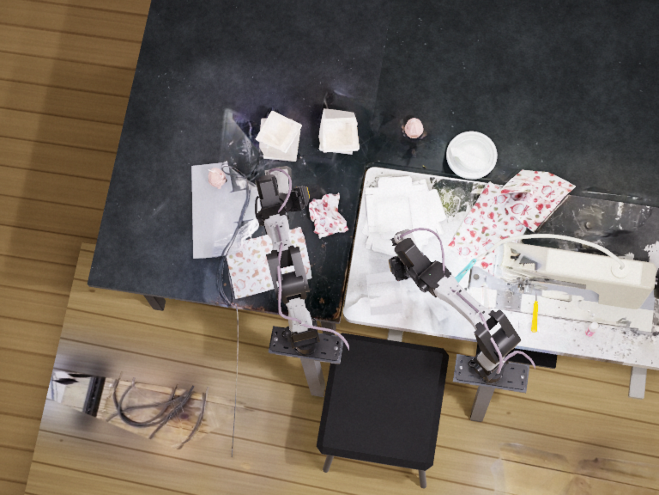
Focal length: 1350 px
From the lens, the spot at pixel (461, 159) is about 4.10 m away.
From the lens, the sewing machine at (577, 271) is about 3.71 m away.
From the lens, the grey plastic packaging at (226, 204) is about 4.09 m away.
From the lens, the white lid at (480, 155) is about 4.10 m away.
From the lens, the spot at pixel (88, 89) is about 4.98 m away.
From the lens, the spot at pixel (446, 180) is about 4.06 m away.
In terms of distance to the camera, between the spot at pixel (70, 70) and the spot at pixel (553, 344) the larger belongs to the spot at pixel (70, 70).
The camera is separated from the spot at pixel (298, 197) by 3.88 m.
